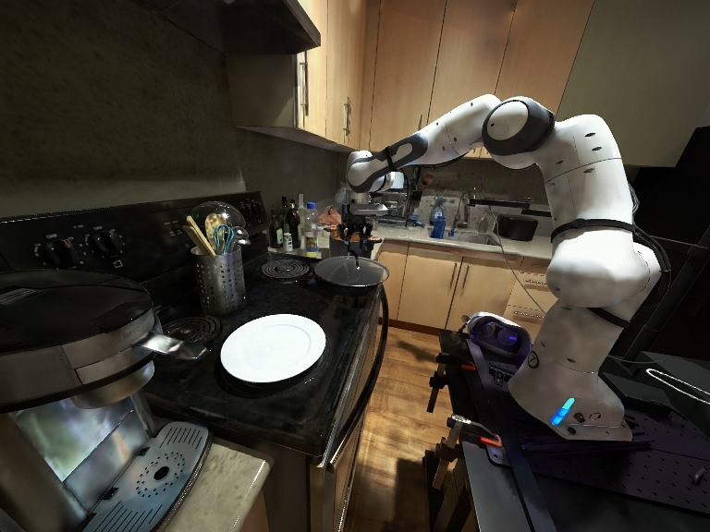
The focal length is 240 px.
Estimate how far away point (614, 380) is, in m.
0.652
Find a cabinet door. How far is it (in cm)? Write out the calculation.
Location: (420, 282)
Edges: (403, 284), (453, 292)
Span in the image = √((453 − 403)² + (292 − 284)²) = 51 px
True span ≈ 39.3 cm
Distance = focal length × true span / span in the image = 240 × 39.3 / 51 = 184.9 cm
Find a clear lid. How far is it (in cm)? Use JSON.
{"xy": [354, 275], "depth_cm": 88.9}
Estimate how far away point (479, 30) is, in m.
1.467
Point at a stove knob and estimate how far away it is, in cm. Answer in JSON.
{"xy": [65, 251], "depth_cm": 45.3}
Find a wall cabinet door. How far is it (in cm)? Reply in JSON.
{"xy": [340, 13], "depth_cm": 115.1}
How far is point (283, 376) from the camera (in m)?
0.459
